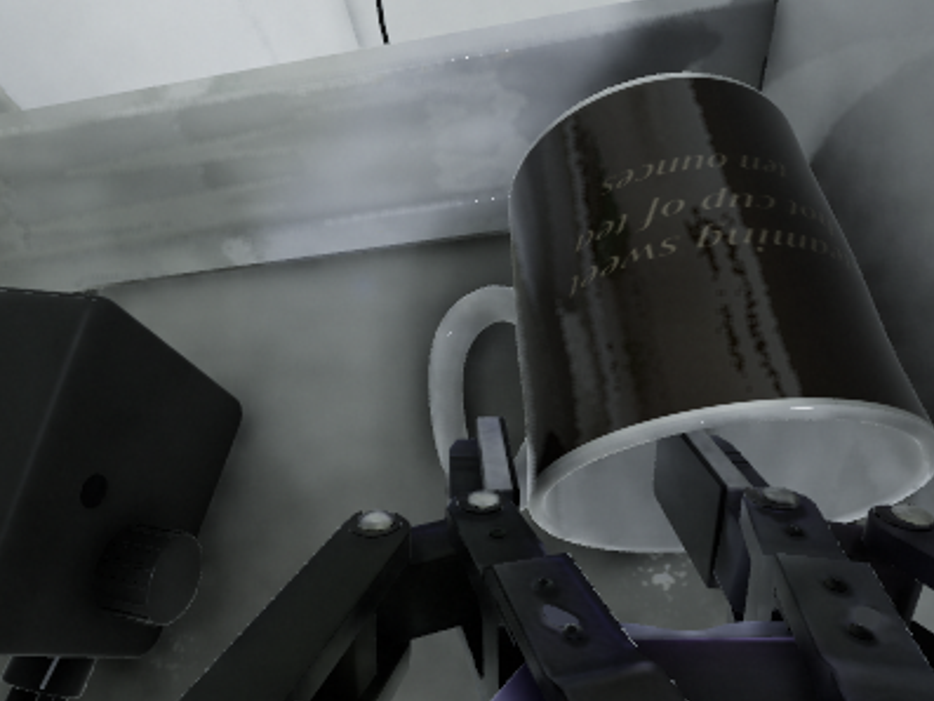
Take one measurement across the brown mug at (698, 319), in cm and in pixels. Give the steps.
True size: about 12.1 cm
Edges: (435, 444), (849, 249)
Size in pixels = sqrt((849 - 435)^2 + (444 - 249)^2) = 458 px
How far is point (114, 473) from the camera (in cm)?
18.4
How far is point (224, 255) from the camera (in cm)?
28.0
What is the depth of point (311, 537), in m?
0.22
